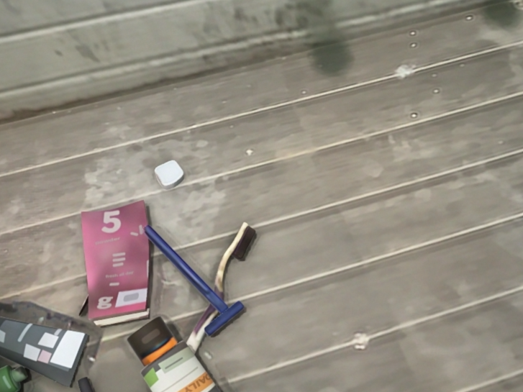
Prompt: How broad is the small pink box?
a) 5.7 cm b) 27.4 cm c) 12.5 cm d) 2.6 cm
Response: a) 5.7 cm

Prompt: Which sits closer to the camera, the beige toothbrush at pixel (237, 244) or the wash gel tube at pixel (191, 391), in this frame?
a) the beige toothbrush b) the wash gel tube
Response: b) the wash gel tube

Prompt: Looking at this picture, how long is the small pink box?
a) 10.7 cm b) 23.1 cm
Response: a) 10.7 cm

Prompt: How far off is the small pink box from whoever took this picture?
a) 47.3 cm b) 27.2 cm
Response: a) 47.3 cm

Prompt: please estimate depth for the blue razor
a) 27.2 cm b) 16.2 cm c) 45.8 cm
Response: c) 45.8 cm

